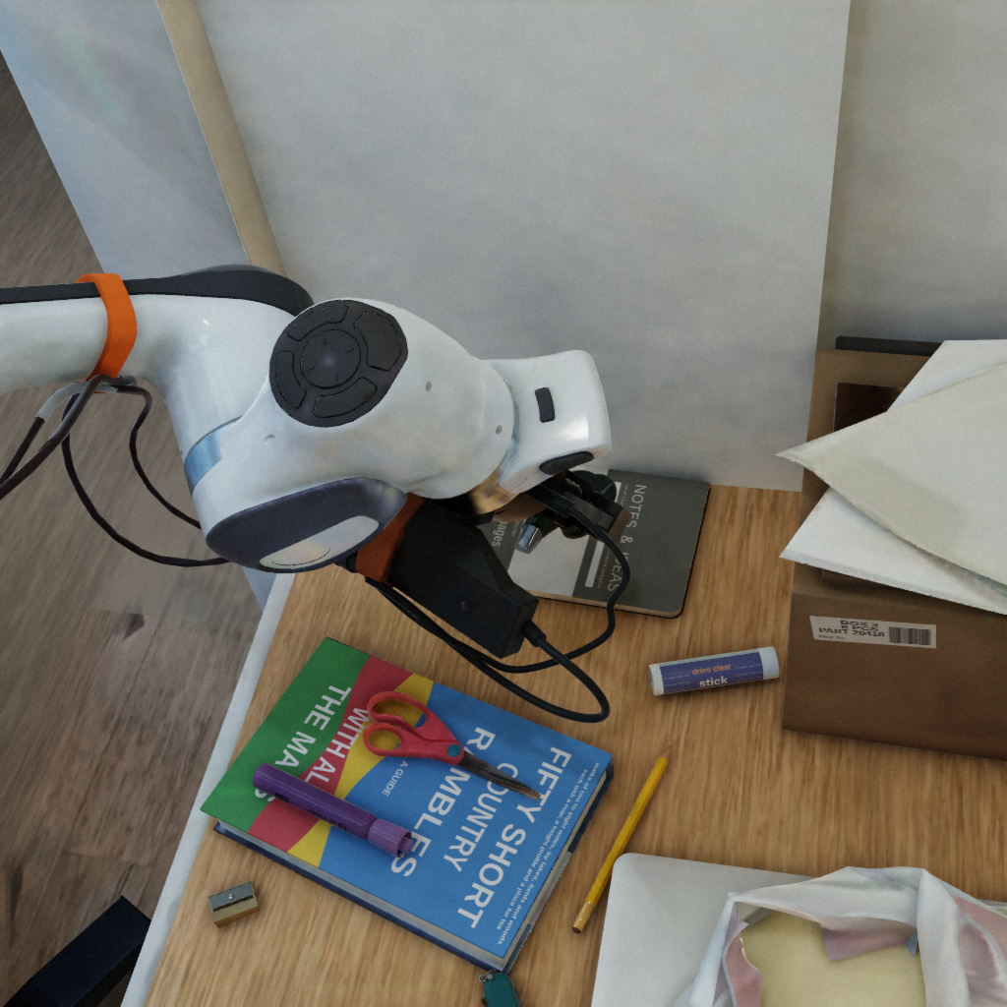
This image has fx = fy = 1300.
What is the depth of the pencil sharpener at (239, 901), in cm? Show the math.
Physical span ≈ 3.1 cm
Opposite edges: (211, 912), (256, 895)
Span in the image = √((256 - 211)² + (912 - 895)²) = 48 px
Depth = focal length · physical span / span in the image = 1300 · 3.1 / 48 = 84.0 cm
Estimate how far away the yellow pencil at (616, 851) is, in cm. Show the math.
Physical span ≈ 15.1 cm
Opposite edges: (575, 932), (673, 739)
Span in the image = √((673 - 575)² + (932 - 739)²) = 216 px
Depth = focal length · physical span / span in the image = 1300 · 15.1 / 216 = 90.9 cm
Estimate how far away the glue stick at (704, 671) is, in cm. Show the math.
Physical span ≈ 8.0 cm
Opposite edges: (650, 680), (761, 663)
Span in the image = √((761 - 650)² + (680 - 663)²) = 112 px
Depth = focal length · physical span / span in the image = 1300 · 8.0 / 112 = 92.9 cm
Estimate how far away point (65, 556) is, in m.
2.052
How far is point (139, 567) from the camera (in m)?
2.019
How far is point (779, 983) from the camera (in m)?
0.784
